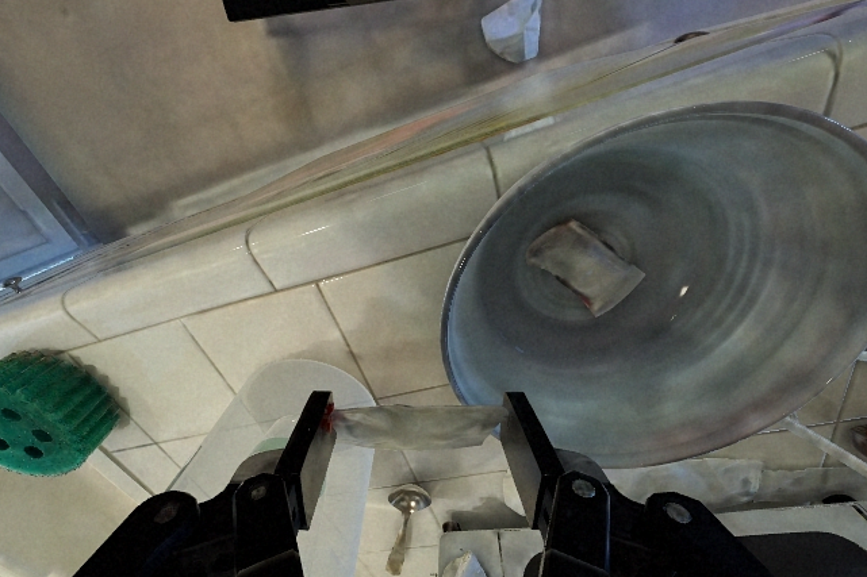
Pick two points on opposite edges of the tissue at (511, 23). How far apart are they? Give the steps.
Actual size ≈ 13.6 cm
Edge pixels: (481, 21), (539, 25)
Size in pixels = √((539 - 481)² + (25 - 21)²) = 58 px
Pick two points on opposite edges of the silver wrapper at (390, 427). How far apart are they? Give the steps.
Actual size ≈ 6.0 cm
Edge pixels: (328, 426), (493, 429)
Size in pixels = √((493 - 328)² + (429 - 426)²) = 165 px
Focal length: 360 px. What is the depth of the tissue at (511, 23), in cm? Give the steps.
Depth = focal length · actual size / size in pixels = 360 · 13.6 / 58 = 84.4 cm
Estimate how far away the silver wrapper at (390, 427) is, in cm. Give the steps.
Depth = focal length · actual size / size in pixels = 360 · 6.0 / 165 = 13.1 cm
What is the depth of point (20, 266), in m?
0.990
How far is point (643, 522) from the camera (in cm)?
8.3
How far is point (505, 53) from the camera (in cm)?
89.2
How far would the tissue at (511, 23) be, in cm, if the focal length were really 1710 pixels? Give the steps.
Depth = focal length · actual size / size in pixels = 1710 · 13.6 / 58 = 401.0 cm
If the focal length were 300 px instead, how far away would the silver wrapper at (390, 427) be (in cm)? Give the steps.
Depth = focal length · actual size / size in pixels = 300 · 6.0 / 165 = 10.9 cm
